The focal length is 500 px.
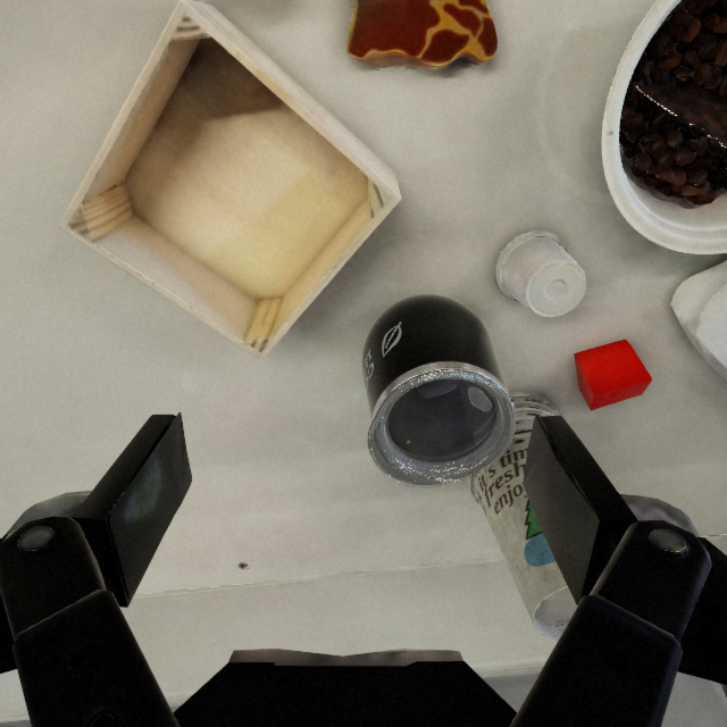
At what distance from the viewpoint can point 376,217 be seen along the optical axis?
0.272m

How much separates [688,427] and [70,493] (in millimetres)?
479

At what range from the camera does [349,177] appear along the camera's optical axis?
0.317 metres

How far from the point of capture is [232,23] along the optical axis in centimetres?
27.7

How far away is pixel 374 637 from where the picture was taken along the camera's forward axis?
473mm

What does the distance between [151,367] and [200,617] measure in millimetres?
285

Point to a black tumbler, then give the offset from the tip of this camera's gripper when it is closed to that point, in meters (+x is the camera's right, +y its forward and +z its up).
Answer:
(435,409), offset (0.043, 0.145, -0.010)

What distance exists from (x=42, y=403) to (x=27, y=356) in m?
0.045

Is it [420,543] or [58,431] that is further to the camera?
[420,543]

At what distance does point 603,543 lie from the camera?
9.0 centimetres

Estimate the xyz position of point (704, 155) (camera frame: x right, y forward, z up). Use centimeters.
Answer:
(19.1, 28.2, 11.7)

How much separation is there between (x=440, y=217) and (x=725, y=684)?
0.296 metres

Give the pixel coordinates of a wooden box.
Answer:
(235, 172)

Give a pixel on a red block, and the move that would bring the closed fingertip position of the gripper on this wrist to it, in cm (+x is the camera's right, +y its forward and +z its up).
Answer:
(627, 374), offset (19.5, 22.9, 0.8)

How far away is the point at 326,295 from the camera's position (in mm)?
364

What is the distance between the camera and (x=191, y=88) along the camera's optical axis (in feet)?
0.948

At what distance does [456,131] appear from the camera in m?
0.308

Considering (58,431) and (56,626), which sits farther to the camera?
(58,431)

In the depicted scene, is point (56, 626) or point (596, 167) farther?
point (596, 167)

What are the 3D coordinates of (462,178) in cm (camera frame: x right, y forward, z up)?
(6.4, 32.3, 11.9)
